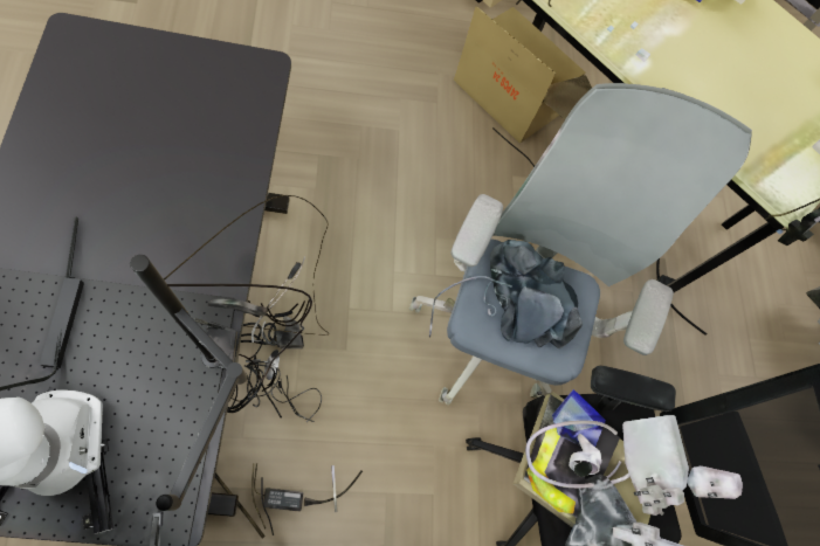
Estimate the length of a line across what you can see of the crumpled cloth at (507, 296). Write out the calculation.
True span ≈ 32.5 cm
Opposite edges: (504, 338), (513, 239)
Span in pixels = √((513 − 504)² + (338 − 239)²) = 99 px
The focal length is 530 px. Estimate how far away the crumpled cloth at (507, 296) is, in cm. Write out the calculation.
Depth = focal length × true span ÷ span in pixels = 530 × 32.5 ÷ 99 = 174.0 cm
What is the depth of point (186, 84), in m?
1.534
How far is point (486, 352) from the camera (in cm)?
173.4
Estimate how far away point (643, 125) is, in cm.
141.7
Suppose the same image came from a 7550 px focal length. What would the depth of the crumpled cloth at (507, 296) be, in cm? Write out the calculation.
Depth = focal length × true span ÷ span in pixels = 7550 × 32.5 ÷ 99 = 2478.5 cm
